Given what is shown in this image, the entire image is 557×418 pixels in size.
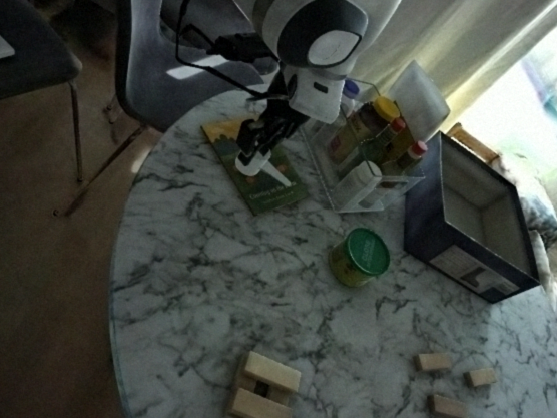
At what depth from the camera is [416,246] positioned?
0.767 metres

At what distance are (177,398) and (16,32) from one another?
991 millimetres

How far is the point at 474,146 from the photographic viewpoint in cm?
170.2

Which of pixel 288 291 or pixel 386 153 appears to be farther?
pixel 386 153

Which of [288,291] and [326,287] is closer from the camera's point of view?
[288,291]

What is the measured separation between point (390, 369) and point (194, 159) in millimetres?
465

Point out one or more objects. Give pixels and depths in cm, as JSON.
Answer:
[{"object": "bottle", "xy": [380, 142], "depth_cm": 70.3}, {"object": "green container", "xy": [366, 242], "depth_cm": 64.5}, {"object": "wooden block", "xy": [272, 375], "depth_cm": 48.8}, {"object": "clear organizer", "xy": [346, 190], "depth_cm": 71.5}, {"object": "dark open box", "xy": [495, 249], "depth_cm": 91.1}]

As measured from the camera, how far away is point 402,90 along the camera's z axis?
2.536ft

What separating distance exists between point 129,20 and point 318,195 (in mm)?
512

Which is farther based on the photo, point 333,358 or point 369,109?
point 369,109

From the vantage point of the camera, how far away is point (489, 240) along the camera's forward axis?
0.943 m

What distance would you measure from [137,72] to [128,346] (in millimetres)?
805

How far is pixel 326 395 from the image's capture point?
1.771 feet

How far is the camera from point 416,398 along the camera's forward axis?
60.7 centimetres

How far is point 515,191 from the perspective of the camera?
948mm

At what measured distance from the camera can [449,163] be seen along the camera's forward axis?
3.151 ft

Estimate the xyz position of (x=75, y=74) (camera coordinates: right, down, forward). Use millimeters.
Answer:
(-496, -331, 1000)

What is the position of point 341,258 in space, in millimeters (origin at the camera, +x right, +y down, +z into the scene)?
(105, 82, 642)
